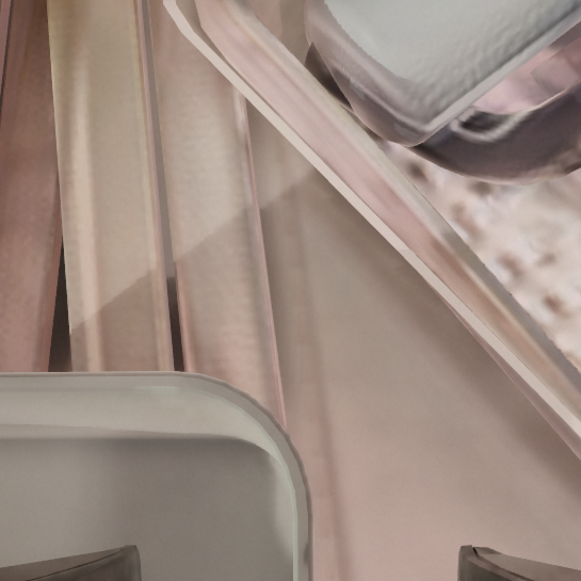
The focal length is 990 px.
| depth reading for the point at (268, 81) | 15.2 cm. |
| 3D distance between the point at (534, 232) and the point at (131, 385) | 9.7 cm. |
| the point at (219, 273) depth | 19.6 cm. |
| the point at (123, 93) depth (from camera) | 19.8 cm. |
| the point at (44, 382) camera depth | 11.3 cm. |
| the point at (229, 199) camera distance | 19.8 cm. |
